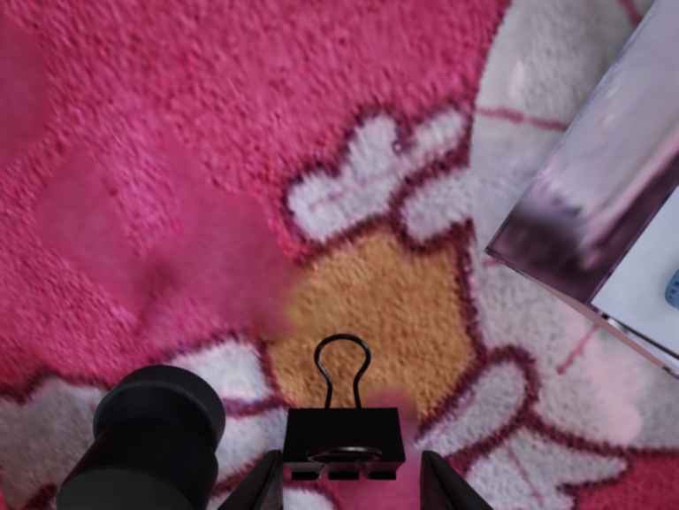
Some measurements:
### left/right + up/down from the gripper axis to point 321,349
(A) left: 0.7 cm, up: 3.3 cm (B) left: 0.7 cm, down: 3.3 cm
A

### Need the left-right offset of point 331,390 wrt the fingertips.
Left: 0.5 cm.

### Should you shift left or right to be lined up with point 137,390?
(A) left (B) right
A

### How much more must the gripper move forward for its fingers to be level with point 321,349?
0.6 cm.

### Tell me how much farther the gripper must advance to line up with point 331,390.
0.5 cm.

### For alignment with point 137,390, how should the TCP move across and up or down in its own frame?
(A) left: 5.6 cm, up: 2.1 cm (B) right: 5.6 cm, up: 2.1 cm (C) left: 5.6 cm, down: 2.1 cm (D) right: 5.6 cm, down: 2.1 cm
A

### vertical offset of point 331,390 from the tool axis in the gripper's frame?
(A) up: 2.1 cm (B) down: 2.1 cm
A

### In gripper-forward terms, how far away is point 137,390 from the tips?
0.5 cm.

